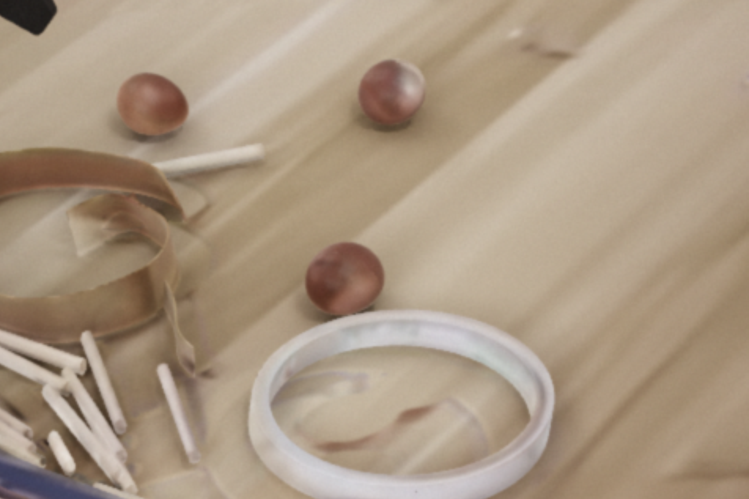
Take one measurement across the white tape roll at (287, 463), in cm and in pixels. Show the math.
Real size: about 9.1 cm
Edge pixels: (248, 411), (552, 411)
Size in the image = 552 - 248 = 304 px
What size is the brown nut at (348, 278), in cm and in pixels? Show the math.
Real size: about 2.6 cm
Edge pixels: (305, 278), (385, 278)
Size in the image = 385 - 305 = 80 px
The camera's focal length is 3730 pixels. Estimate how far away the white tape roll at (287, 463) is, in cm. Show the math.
Distance = focal length * real size / size in the image = 3730 * 9.1 / 304 = 111.7 cm
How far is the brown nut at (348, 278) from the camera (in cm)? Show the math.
Distance = focal length * real size / size in the image = 3730 * 2.6 / 80 = 121.2 cm
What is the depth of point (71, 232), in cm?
121.1
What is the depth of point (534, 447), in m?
1.112
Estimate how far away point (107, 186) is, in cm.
124.8
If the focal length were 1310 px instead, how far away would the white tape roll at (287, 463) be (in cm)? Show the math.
Distance = focal length * real size / size in the image = 1310 * 9.1 / 304 = 39.2 cm
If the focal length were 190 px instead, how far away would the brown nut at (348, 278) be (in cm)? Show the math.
Distance = focal length * real size / size in the image = 190 * 2.6 / 80 = 6.2 cm
